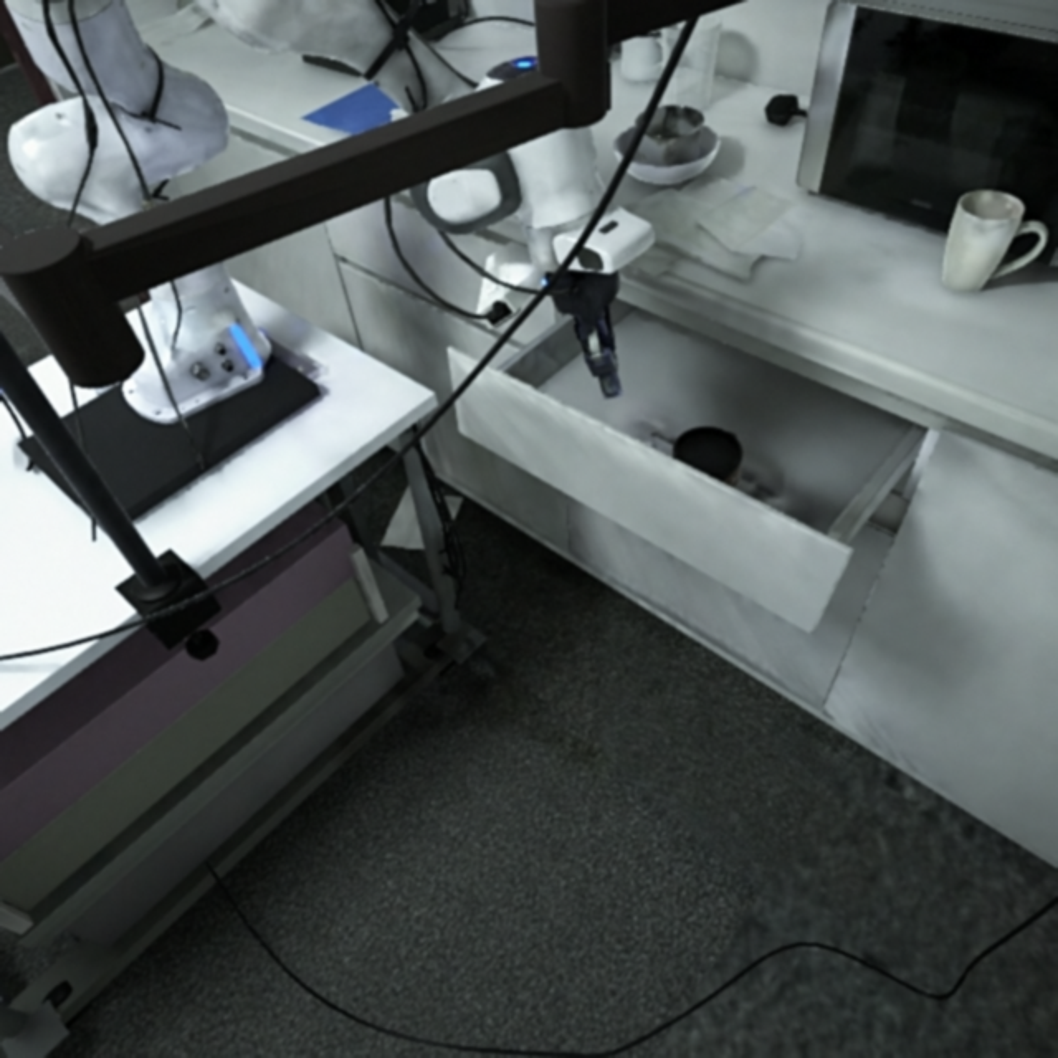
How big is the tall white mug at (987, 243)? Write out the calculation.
Physical size ≈ 10.2 cm
Edge pixels: (949, 234), (1036, 256)
Size in the image = √((1036 - 949)² + (256 - 234)²) = 90 px
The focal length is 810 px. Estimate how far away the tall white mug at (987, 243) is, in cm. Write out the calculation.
Depth = focal length × physical size / size in the image = 810 × 10.2 / 90 = 91.8 cm
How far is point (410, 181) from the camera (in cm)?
36.2
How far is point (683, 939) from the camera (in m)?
1.371
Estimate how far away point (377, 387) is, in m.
1.208
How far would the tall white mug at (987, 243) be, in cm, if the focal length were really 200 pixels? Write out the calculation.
Depth = focal length × physical size / size in the image = 200 × 10.2 / 90 = 22.7 cm
